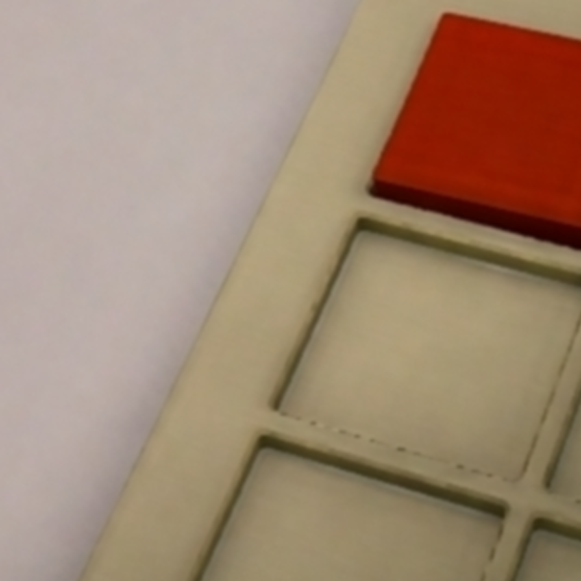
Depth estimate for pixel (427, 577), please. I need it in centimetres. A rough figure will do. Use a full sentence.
Looking through the camera, pixel (427, 577) is about 23 centimetres away.
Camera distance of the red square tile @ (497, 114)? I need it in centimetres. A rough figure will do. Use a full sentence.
The estimated depth of the red square tile @ (497, 114) from the camera is 26 centimetres.
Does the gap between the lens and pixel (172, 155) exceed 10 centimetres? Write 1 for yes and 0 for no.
1
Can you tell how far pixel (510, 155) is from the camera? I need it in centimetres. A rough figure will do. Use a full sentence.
Looking through the camera, pixel (510, 155) is about 25 centimetres away.
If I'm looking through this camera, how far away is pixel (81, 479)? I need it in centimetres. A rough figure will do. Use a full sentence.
Pixel (81, 479) lies at roughly 25 centimetres from the camera.
